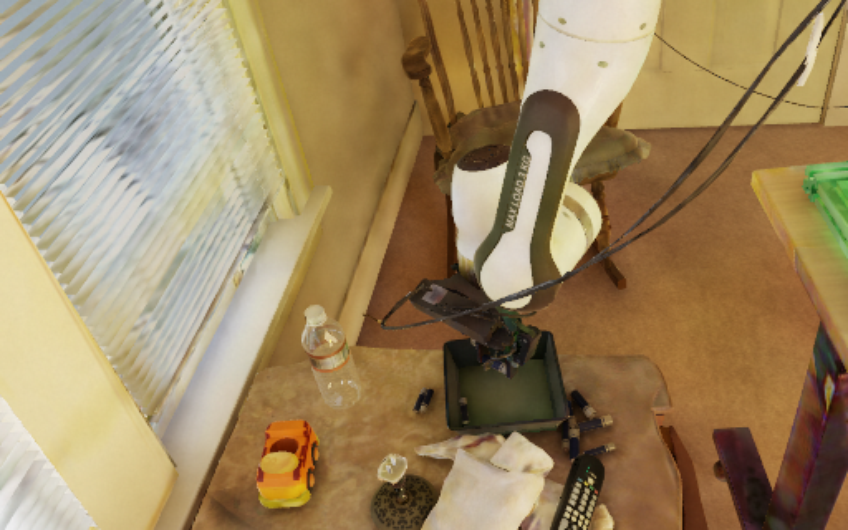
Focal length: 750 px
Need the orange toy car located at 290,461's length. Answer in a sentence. It comes to about 4.7 in.
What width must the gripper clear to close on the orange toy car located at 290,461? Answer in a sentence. It's about 3.2 in across.
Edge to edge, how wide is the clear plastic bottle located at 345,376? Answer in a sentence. I'd estimate 2.4 in.
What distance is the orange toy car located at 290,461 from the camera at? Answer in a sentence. The camera is 40.9 in from the orange toy car located at 290,461.
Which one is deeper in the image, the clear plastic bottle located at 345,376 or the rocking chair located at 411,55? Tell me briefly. Farther: the rocking chair
